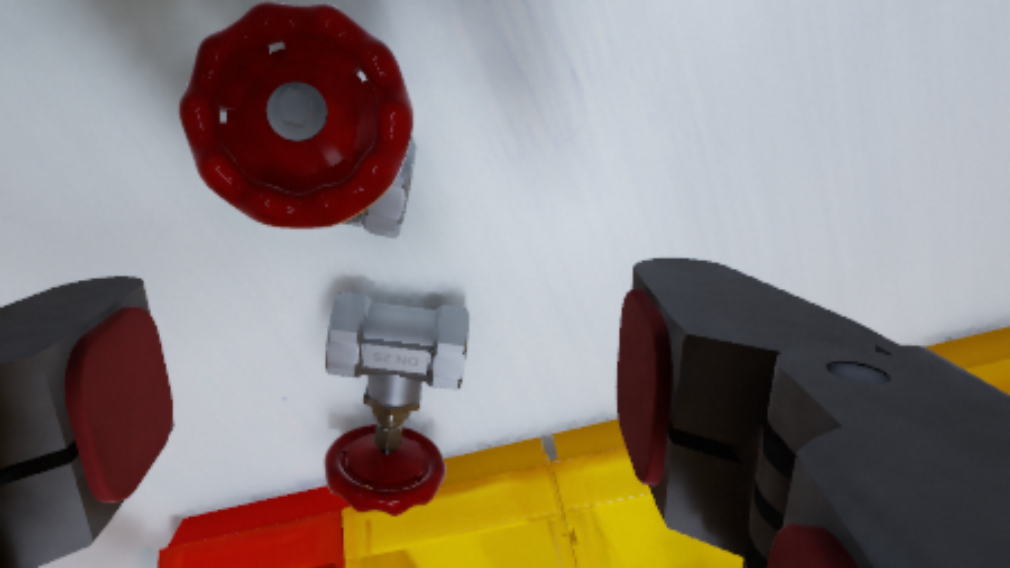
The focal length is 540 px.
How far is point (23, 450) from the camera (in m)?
0.080
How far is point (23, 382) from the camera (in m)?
0.078
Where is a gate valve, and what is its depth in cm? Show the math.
Location: (281, 104)
Endpoints: (179, 105), (412, 125)
Apparent size = sqrt((412 - 179)^2 + (125 - 105)^2) = 234 px
Actual size ≈ 6.1 cm
Depth = focal length * actual size / apparent size = 540 * 6.1 / 234 = 14.1 cm
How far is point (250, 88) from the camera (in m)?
0.150
